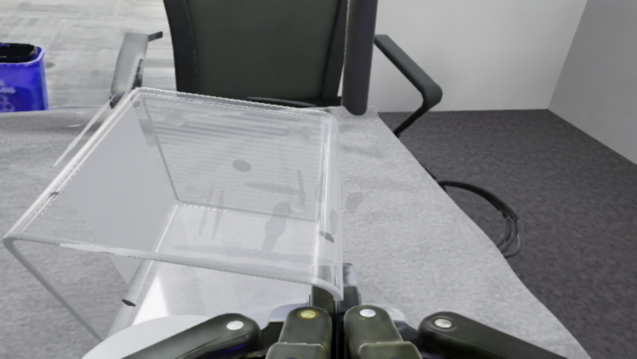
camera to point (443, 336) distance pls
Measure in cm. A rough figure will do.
11 centimeters
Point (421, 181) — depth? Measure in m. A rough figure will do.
0.38 meters
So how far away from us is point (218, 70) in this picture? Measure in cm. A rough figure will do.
110 centimeters
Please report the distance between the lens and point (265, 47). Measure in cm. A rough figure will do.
111 centimeters
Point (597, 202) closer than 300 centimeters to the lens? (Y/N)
Y
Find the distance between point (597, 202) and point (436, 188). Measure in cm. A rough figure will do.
174 centimeters
